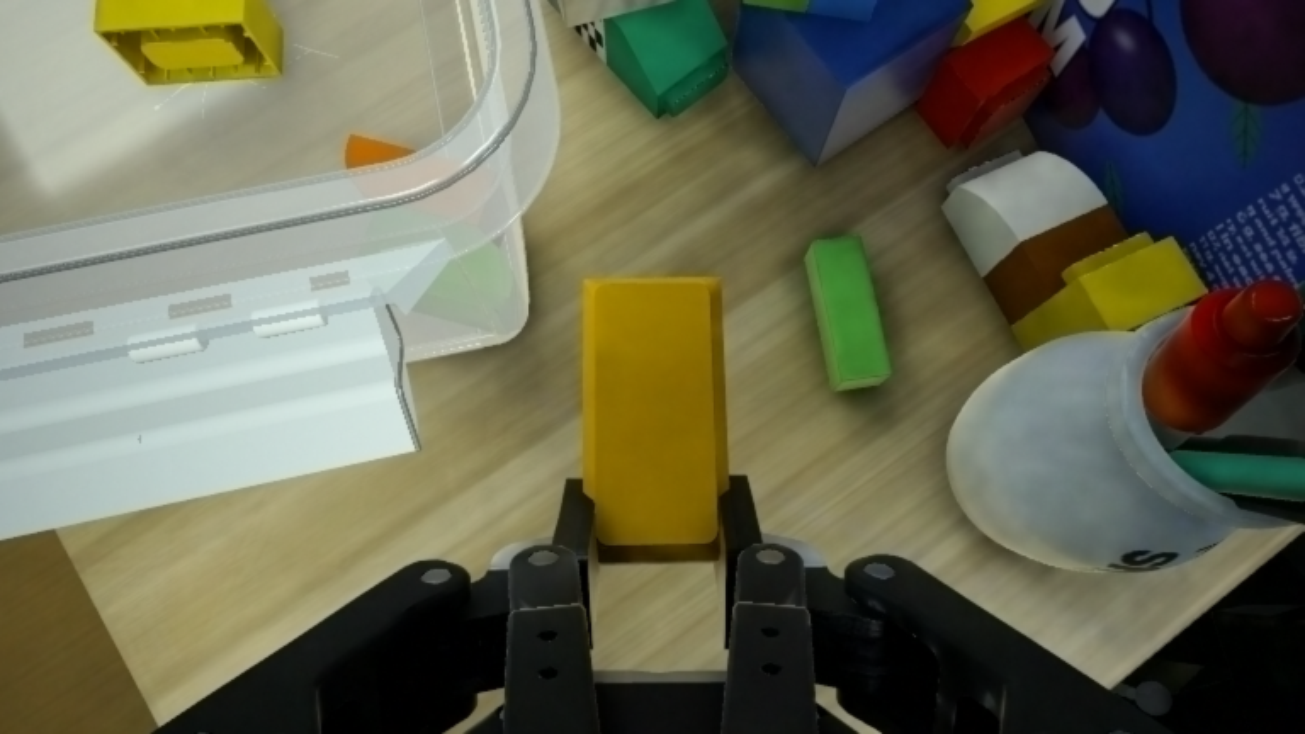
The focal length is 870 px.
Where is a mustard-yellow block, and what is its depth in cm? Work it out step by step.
Position in the image: (646, 491)
Opposite edges: (655, 278), (655, 563)
Apparent size = 563 − 278 = 285 px
Real size ≈ 6.3 cm
Distance from the camera = focal length × real size ÷ apparent size = 870 × 6.3 ÷ 285 = 19.2 cm
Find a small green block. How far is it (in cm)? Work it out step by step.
Position in the image: (847, 340)
Opposite edges: (832, 237), (862, 387)
Apparent size = √((862 − 832)² + (387 − 237)²) = 153 px
Real size ≈ 5.0 cm
Distance from the camera = focal length × real size ÷ apparent size = 870 × 5.0 ÷ 153 = 28.4 cm
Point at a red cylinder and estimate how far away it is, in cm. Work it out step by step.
Position in the image: (1193, 393)
Opposite edges: (1185, 317), (1253, 397)
Apparent size = √((1253 − 1185)² + (397 − 317)²) = 105 px
Real size ≈ 2.1 cm
Distance from the camera = focal length × real size ÷ apparent size = 870 × 2.1 ÷ 105 = 17.4 cm
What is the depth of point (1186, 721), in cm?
42.6
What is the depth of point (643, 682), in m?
0.127
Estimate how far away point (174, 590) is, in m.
0.271
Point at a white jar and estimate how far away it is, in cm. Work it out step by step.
Position in the image: (1088, 462)
Opposite edges: (1069, 334), (1148, 572)
Apparent size = √((1148 − 1069)² + (572 − 334)²) = 251 px
Real size ≈ 6.3 cm
Distance from the camera = focal length × real size ÷ apparent size = 870 × 6.3 ÷ 251 = 21.8 cm
